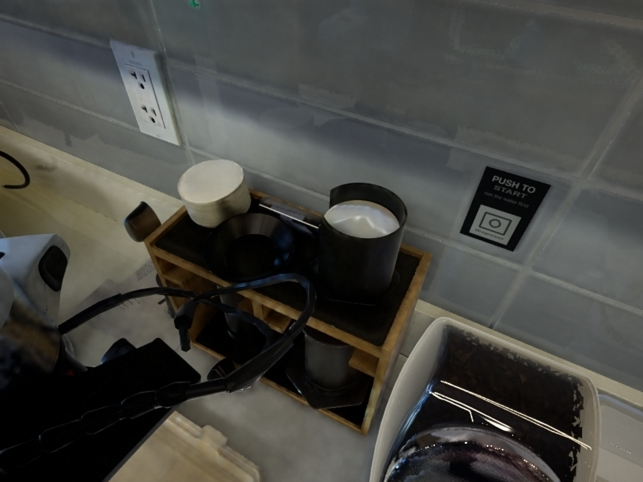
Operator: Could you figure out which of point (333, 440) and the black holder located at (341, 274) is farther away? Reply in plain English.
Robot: It's point (333, 440).
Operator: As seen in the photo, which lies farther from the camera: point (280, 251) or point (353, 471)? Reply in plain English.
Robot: The farther one is point (353, 471).
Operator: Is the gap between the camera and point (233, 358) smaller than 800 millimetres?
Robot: Yep.
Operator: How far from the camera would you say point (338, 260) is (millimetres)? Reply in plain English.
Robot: Estimated at 308 millimetres.
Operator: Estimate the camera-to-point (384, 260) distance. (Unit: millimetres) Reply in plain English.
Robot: Depth: 307 millimetres.
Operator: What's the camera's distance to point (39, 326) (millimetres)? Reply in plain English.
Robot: Roughly 215 millimetres.
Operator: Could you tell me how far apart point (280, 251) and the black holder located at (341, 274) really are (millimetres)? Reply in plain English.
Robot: Approximately 73 millimetres.
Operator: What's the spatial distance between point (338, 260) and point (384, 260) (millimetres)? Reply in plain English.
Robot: I get 35 millimetres.
